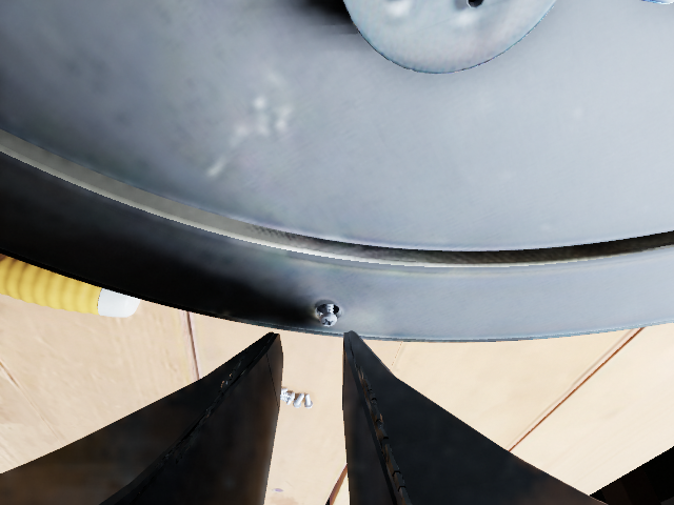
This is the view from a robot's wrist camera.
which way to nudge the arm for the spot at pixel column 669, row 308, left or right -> Right
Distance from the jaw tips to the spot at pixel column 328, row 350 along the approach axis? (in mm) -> Approximately 45 mm
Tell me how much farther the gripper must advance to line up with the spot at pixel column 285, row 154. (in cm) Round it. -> Approximately 1 cm
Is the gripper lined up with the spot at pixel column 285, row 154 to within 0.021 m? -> No
